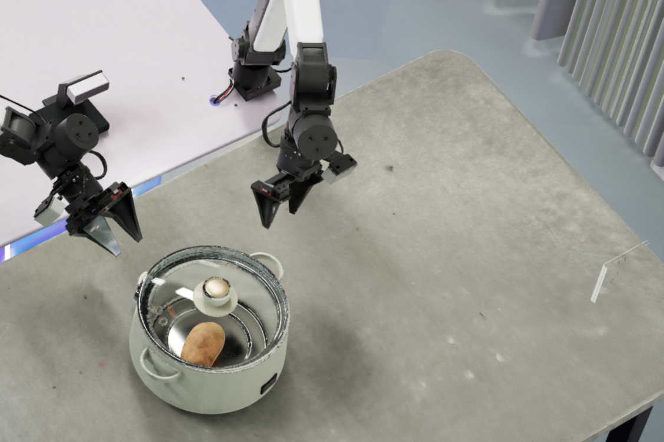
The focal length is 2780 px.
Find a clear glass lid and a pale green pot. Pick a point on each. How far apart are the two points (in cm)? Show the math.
Clear glass lid: pixel (223, 300), depth ≈ 426.8 cm
Pale green pot: pixel (200, 399), depth ≈ 430.2 cm
Offset in the image plane ≈ 15.7 cm
Depth offset = 430.2 − 426.8 = 3.4 cm
Distance = √(offset in the image plane² + depth offset²) = √(15.7² + 3.4²) = 16.1 cm
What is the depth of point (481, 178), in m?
4.72
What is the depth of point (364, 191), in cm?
467.1
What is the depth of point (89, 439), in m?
4.31
